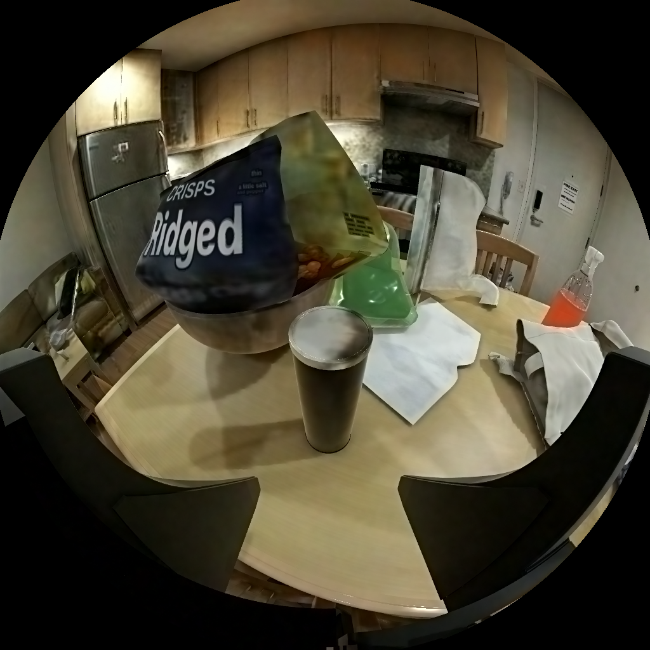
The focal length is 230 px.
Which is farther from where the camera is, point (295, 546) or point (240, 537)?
point (295, 546)

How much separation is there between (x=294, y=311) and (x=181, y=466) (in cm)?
24.6

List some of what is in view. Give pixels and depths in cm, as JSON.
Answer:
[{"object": "dark blue snack bag", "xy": [239, 264], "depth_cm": 17.7}, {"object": "white paper sheet", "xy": [415, 383], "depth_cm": 31.3}, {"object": "dark brown tumbler", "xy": [323, 416], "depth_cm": 17.8}]

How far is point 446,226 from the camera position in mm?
391

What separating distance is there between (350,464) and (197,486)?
0.732ft

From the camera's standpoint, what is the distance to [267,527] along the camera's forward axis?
0.561 ft

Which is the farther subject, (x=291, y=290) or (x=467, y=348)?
(x=467, y=348)

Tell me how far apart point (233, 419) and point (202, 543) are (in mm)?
253

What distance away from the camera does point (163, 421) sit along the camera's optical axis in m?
0.256

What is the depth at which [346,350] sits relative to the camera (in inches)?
5.51

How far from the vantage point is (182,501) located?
0.040 meters

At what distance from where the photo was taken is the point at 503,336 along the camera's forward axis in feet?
1.280

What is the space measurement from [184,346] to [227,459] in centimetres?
23.7

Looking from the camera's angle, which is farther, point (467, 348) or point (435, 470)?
point (467, 348)

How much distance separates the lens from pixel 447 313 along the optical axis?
44.5 cm

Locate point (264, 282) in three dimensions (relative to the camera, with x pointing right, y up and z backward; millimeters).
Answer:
(-55, 38, -202)

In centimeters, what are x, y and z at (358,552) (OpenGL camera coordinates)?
(3.4, -22.9, -15.1)

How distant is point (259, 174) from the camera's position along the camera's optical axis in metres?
0.132
